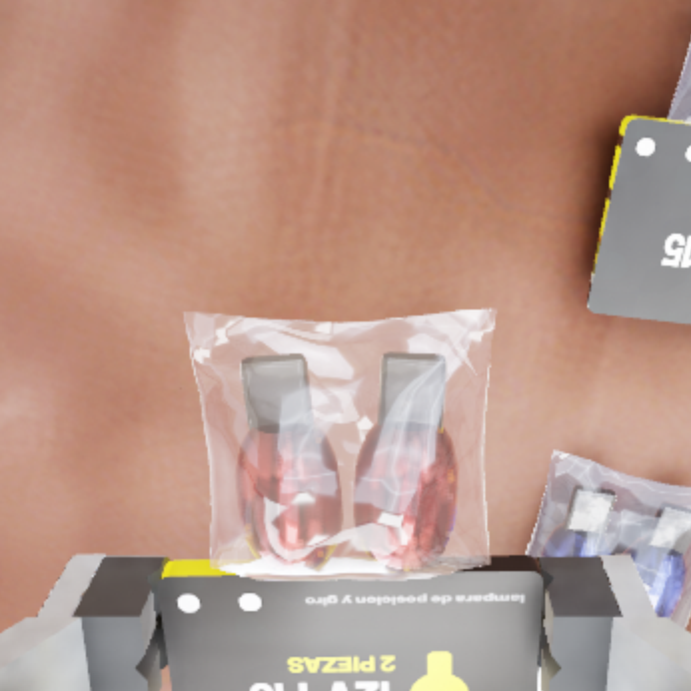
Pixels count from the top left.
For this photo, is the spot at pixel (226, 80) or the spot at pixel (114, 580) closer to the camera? spot at pixel (114, 580)
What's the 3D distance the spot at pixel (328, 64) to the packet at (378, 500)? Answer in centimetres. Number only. 8.8
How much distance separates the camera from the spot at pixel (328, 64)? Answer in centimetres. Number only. 17.1
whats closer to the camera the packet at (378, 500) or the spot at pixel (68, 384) packet at (378, 500)
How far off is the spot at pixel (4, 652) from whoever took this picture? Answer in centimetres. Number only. 12.2
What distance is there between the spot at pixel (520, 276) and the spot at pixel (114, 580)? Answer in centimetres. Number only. 9.8
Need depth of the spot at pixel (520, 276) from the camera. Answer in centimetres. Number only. 18.4
